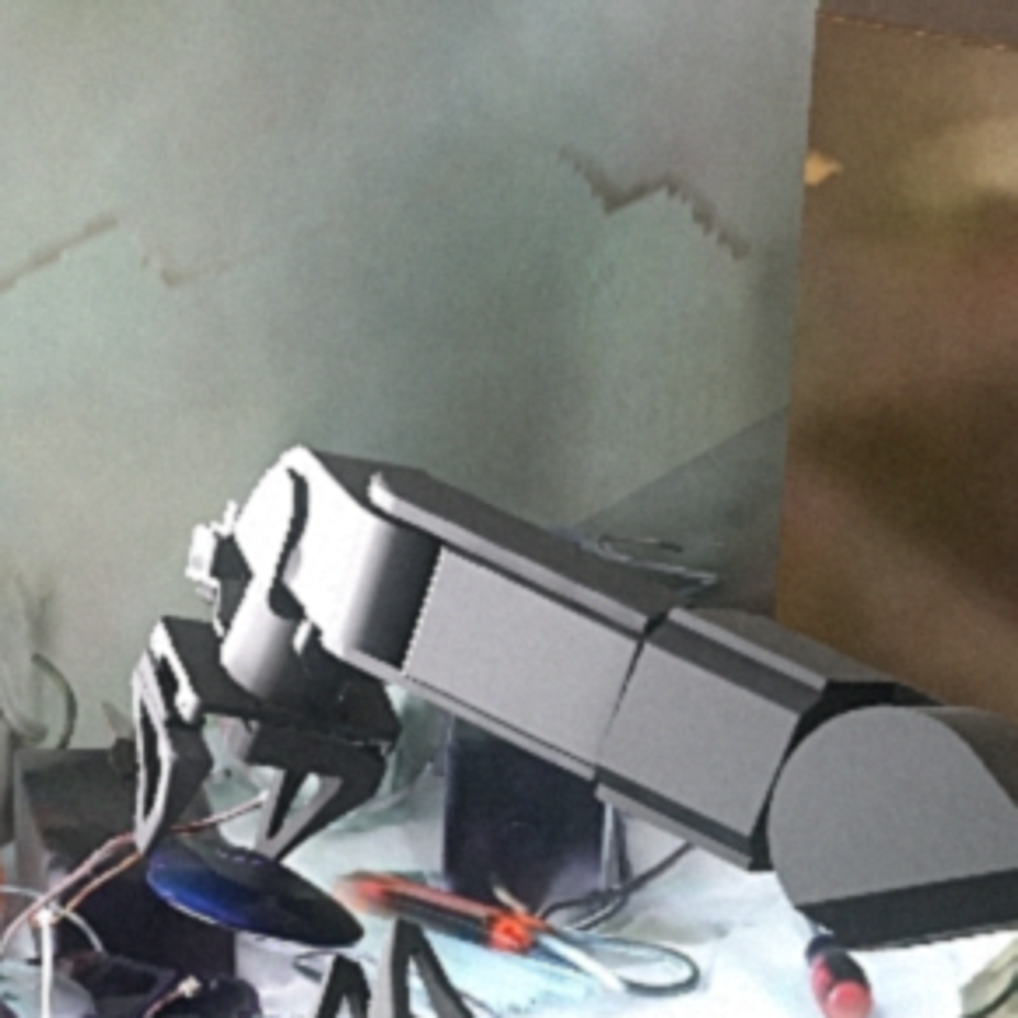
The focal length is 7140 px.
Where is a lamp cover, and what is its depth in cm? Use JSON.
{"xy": [239, 904], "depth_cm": 306.7}
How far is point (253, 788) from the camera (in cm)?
380.7
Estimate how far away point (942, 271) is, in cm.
378.9
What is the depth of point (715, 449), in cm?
436.8
